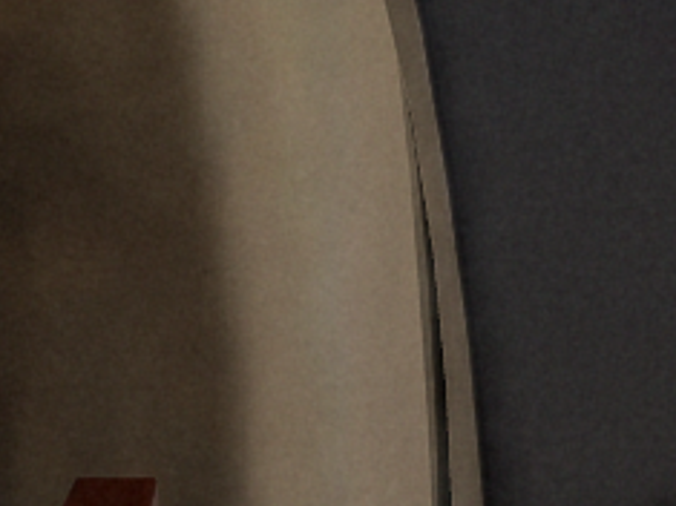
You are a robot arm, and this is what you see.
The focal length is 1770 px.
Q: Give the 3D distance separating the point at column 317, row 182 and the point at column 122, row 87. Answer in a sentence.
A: The vector from the point at column 317, row 182 to the point at column 122, row 87 has a length of 22 millimetres.
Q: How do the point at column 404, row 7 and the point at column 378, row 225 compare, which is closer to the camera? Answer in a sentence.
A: Between the point at column 378, row 225 and the point at column 404, row 7, the nearer to the camera turns out to be the point at column 404, row 7.
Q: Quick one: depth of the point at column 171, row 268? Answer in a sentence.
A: The z-distance from the camera to the point at column 171, row 268 is 170 millimetres.
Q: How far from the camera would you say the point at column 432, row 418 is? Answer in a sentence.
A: The camera depth at the point at column 432, row 418 is 117 millimetres.
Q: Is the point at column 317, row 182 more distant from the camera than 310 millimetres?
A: No.
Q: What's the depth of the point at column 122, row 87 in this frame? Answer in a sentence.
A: Relative to the camera, the point at column 122, row 87 sits at a depth of 174 millimetres.
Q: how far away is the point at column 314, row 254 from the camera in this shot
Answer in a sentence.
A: The camera's distance to the point at column 314, row 254 comes out to 170 millimetres.
